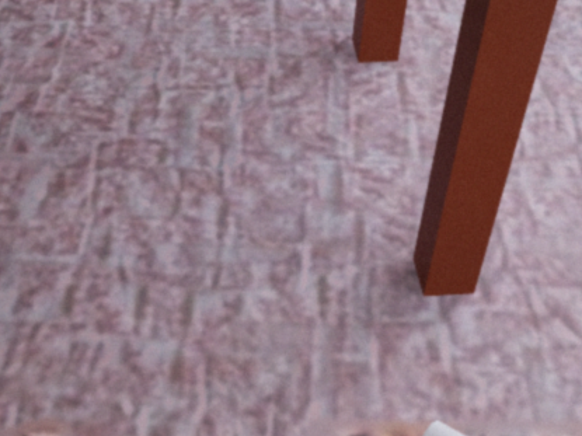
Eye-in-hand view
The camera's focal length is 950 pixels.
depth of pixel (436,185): 1.034 metres
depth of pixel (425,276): 1.099 metres
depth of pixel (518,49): 0.878 metres
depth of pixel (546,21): 0.860 metres
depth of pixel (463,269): 1.088 metres
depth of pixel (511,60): 0.886 metres
